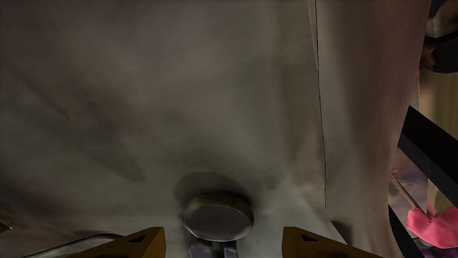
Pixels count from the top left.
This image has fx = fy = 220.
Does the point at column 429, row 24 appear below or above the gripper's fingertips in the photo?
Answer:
above
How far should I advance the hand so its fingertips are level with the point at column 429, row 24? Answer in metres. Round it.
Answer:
0.29 m
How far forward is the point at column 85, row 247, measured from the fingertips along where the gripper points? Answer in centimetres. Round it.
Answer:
2 cm
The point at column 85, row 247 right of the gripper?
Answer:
no
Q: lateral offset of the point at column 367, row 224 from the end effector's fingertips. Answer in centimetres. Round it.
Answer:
right 6 cm
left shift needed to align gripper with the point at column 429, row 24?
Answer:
no
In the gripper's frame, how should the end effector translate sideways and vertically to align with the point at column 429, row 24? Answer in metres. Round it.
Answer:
right 0.31 m, up 0.10 m
